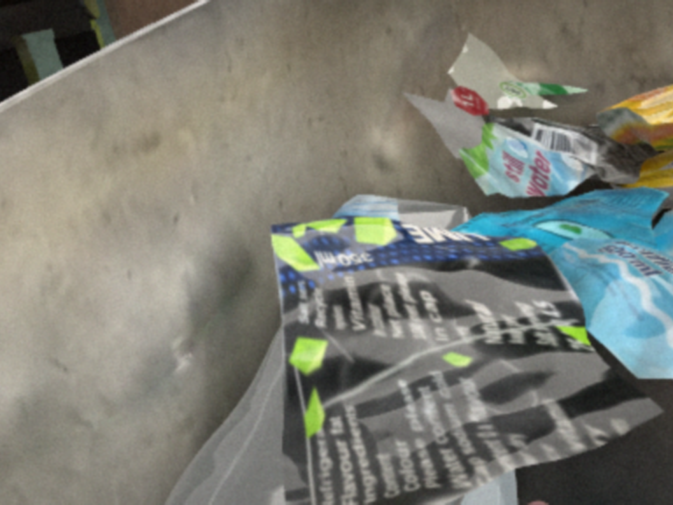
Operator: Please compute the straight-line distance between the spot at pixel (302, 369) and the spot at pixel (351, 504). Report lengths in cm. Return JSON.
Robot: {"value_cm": 4.2}
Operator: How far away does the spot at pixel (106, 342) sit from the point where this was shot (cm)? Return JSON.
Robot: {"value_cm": 17.3}
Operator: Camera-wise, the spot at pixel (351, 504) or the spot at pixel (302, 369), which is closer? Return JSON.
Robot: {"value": "spot at pixel (351, 504)"}
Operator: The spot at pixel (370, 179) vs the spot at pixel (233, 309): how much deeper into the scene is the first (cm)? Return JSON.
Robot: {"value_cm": 5.5}
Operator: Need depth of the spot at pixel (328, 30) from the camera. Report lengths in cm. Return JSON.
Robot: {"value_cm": 26.2}
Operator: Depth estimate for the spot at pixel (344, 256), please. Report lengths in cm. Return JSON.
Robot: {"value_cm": 18.9}
